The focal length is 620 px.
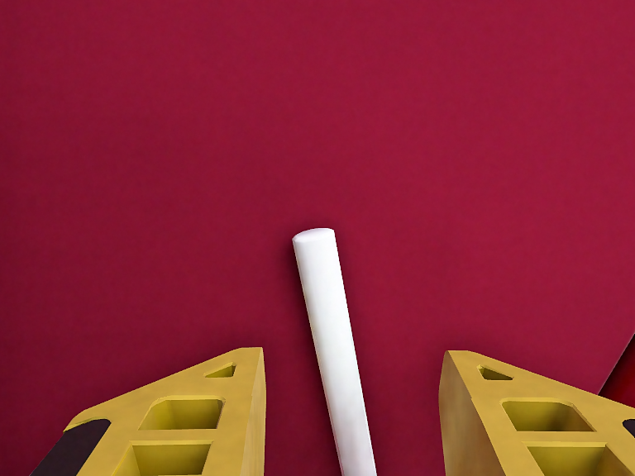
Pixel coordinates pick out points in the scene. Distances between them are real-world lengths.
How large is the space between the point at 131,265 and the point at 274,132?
0.126 feet

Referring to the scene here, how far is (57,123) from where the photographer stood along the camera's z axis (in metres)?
0.11

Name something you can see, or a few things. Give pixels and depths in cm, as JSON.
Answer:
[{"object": "white stick", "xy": [343, 406], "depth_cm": 13.1}]

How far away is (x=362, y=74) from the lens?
104mm

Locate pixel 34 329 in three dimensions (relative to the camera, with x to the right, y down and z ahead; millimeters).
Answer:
(-57, 18, 126)

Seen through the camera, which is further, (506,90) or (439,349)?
(439,349)

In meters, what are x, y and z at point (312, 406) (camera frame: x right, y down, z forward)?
(-0.001, 0.037, 0.136)

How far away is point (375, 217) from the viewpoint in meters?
0.12

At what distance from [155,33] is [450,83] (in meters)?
0.05

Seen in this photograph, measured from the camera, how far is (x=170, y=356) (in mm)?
129

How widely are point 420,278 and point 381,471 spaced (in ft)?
0.17

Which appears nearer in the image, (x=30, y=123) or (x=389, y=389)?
(x=30, y=123)

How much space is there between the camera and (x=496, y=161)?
0.367 feet

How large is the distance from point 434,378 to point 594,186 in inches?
2.00

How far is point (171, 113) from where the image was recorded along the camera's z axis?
0.11 m

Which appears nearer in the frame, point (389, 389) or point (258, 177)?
point (258, 177)

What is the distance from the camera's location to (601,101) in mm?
107

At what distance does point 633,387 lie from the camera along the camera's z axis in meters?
0.13
